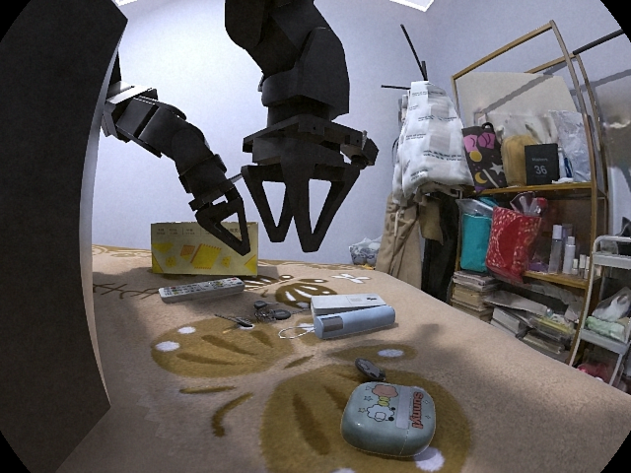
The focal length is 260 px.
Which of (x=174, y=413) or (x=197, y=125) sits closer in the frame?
(x=174, y=413)

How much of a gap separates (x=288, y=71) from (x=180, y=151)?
0.21 meters

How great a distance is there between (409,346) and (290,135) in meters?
0.26

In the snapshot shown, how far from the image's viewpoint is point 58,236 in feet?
0.22

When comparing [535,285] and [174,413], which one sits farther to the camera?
[535,285]

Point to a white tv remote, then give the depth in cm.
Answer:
(204, 291), 37.5 cm

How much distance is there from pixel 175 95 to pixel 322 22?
1.81 m

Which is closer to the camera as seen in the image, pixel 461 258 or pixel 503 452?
pixel 503 452

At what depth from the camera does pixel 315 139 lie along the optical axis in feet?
0.69

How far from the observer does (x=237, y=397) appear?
16.4 centimetres

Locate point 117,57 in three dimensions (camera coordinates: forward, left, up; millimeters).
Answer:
(345, 439, 398)

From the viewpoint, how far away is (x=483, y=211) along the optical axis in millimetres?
941

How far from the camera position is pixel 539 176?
2.222ft

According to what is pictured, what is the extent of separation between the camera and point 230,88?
149.6cm

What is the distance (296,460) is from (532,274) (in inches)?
40.07

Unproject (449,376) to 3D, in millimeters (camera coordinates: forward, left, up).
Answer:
(196, -128, -135)

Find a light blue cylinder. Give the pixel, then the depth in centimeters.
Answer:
[382, 317], 32.0 centimeters

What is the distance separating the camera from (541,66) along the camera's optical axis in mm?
693

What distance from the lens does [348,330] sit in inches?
11.88
